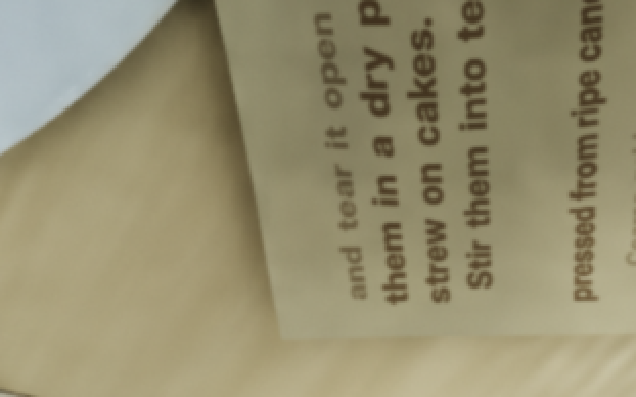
The direct distance between the tan packet at pixel 577,37 and the surface at 432,199 works out to 2 centimeters.
Looking through the camera, the tan packet at pixel 577,37 is about 11 centimeters away.
Judging by eye, the surface at 328,31 is 11 centimeters from the camera.
Between the surface at 43,66 and the surface at 571,395, the one closer to the camera is the surface at 43,66.
The real-world distance between the surface at 240,131 and the surface at 571,395 is approximately 5 centimeters.
